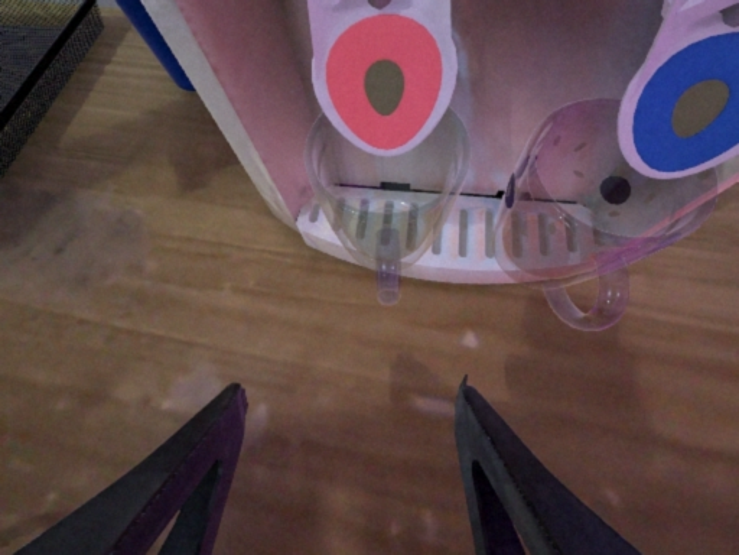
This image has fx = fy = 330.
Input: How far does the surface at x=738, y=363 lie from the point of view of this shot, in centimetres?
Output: The camera is 20.3 cm from the surface at x=738, y=363.
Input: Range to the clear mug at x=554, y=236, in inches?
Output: Roughly 5.5 in from the viewpoint.
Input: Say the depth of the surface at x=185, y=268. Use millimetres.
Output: 247 mm from the camera.
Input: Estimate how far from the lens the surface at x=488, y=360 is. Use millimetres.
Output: I'd say 210 mm.
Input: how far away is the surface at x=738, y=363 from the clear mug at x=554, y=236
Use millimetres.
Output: I get 177 mm.
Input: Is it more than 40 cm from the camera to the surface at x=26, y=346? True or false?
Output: False
